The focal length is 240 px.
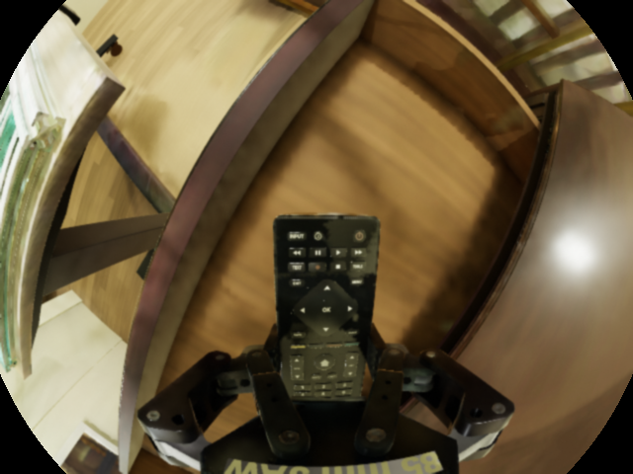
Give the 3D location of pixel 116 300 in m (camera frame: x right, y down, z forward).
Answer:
(-1.048, 0.334, 0.901)

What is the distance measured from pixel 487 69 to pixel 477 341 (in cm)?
23.7

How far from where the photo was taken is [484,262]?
0.265m

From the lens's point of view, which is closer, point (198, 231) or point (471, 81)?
point (198, 231)

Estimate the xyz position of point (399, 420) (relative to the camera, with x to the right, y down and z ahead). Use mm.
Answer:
(29, 65, 63)

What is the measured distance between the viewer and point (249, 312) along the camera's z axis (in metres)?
0.246

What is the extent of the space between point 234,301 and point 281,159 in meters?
0.158

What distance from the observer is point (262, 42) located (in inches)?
30.71

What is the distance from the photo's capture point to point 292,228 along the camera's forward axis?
0.381 ft

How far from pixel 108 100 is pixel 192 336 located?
0.273m

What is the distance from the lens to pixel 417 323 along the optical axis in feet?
0.878

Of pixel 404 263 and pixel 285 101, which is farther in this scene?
pixel 404 263

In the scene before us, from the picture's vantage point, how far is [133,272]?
890 mm

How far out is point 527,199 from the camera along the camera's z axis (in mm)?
144

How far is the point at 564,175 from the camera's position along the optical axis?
109 millimetres

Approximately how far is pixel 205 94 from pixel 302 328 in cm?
104.6

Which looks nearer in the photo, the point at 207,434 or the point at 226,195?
the point at 226,195
